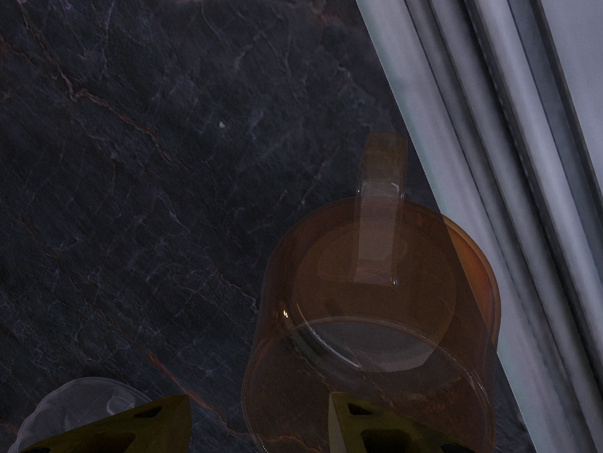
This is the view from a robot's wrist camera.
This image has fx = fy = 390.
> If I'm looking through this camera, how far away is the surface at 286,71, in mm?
168 millimetres.
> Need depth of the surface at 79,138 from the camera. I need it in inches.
8.0 inches.
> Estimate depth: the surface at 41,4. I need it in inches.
7.2 inches.
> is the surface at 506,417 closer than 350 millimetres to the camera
Yes.
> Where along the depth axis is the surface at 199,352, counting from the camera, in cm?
23.1 centimetres.
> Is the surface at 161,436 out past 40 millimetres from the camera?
Yes.
